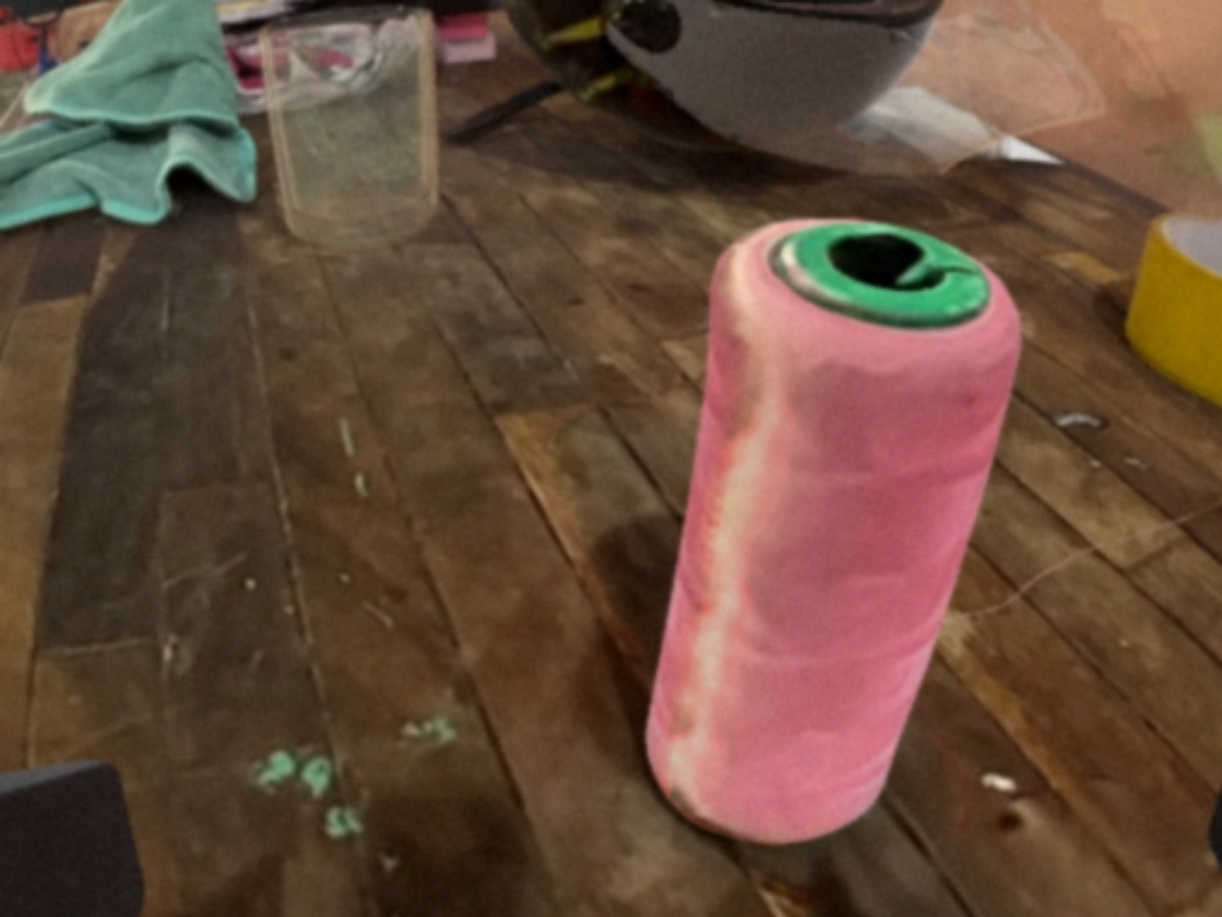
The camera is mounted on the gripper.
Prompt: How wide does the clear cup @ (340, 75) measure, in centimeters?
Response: 7.5 centimeters

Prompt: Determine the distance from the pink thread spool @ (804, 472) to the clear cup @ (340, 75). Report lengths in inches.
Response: 12.0 inches

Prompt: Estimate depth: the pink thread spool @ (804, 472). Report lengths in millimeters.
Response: 118 millimeters

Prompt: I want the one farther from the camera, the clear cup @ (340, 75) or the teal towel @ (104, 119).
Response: The teal towel

